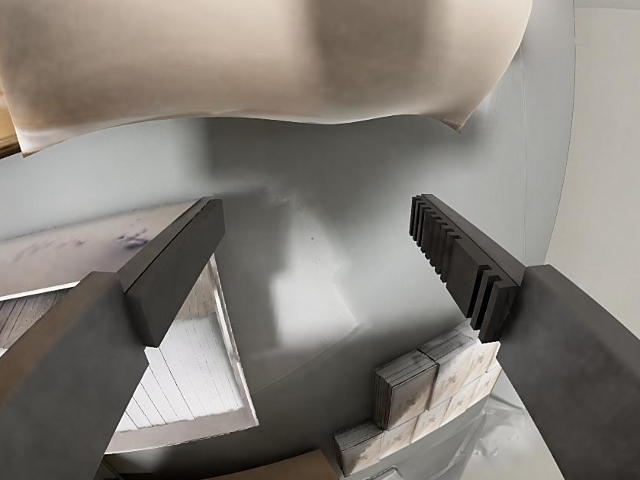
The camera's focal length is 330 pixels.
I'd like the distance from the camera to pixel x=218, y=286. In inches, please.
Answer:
4.7 in
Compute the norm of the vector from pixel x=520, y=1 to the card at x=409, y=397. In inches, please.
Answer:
12.8 in
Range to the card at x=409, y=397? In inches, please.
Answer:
11.6 in
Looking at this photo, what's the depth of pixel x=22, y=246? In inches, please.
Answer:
4.7 in
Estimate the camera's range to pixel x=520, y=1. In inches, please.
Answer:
2.3 in
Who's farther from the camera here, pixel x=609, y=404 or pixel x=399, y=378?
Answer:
pixel x=399, y=378
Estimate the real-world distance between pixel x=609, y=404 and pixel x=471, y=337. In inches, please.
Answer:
12.7 in
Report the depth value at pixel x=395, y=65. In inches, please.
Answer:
2.6 in
